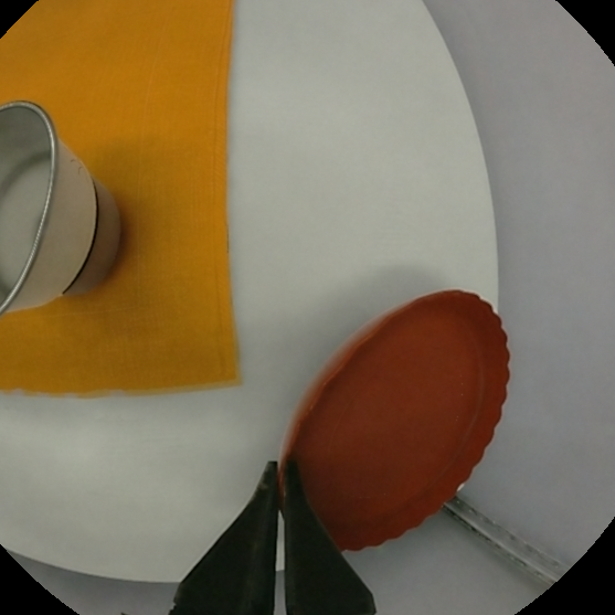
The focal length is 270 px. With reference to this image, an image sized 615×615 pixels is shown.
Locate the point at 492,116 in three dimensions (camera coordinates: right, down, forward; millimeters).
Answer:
(221, -217, 203)

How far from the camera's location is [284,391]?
0.547 ft

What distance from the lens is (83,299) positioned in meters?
0.116

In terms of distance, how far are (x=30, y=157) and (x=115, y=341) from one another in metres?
0.110

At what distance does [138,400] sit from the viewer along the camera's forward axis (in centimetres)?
13.4

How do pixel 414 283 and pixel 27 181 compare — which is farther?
pixel 414 283

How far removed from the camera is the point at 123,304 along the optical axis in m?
0.124

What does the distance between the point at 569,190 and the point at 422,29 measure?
0.870 feet

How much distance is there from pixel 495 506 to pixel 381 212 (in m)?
0.403

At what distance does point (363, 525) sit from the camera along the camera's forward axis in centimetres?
14.4

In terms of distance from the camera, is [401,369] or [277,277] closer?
[401,369]

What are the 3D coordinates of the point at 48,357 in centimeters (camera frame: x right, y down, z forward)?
(-15.8, 3.4, 10.8)

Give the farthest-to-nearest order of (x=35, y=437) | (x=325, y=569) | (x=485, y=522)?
1. (x=485, y=522)
2. (x=35, y=437)
3. (x=325, y=569)

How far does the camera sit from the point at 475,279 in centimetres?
22.5

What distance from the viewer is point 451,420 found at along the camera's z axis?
164 millimetres

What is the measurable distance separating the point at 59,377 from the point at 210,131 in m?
0.179

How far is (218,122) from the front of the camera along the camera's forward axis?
130 mm
